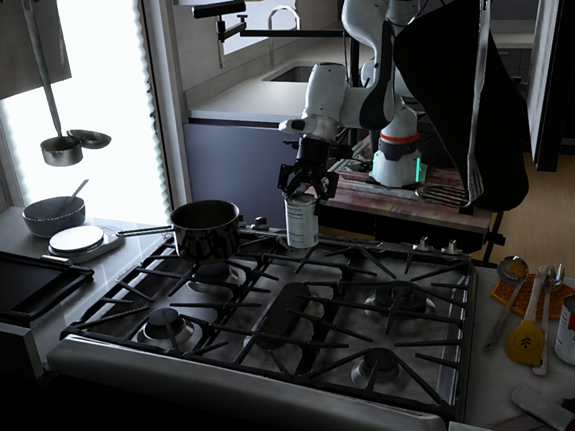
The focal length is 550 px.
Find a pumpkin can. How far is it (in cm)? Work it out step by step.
Position in the image: (306, 220)
Edge pixels: (300, 193), (303, 249)
Size in the image = √((303 - 300)² + (249 - 193)²) = 56 px
Real size ≈ 13.2 cm
Depth = focal length · real size / size in the image = 550 · 13.2 / 56 = 129.6 cm
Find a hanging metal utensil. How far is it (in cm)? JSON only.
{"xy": [62, 147], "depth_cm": 106.7}
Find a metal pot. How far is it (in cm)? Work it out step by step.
Position in the image: (208, 238)
Edge pixels: (116, 232), (239, 232)
Size in the image = 239 - 116 = 123 px
Real size ≈ 28.6 cm
Depth = focal length · real size / size in the image = 550 · 28.6 / 123 = 127.9 cm
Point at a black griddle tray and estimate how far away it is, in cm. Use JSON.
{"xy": [30, 279], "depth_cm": 136.3}
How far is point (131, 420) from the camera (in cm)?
105.8
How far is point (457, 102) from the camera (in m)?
0.87
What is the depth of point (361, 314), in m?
1.25
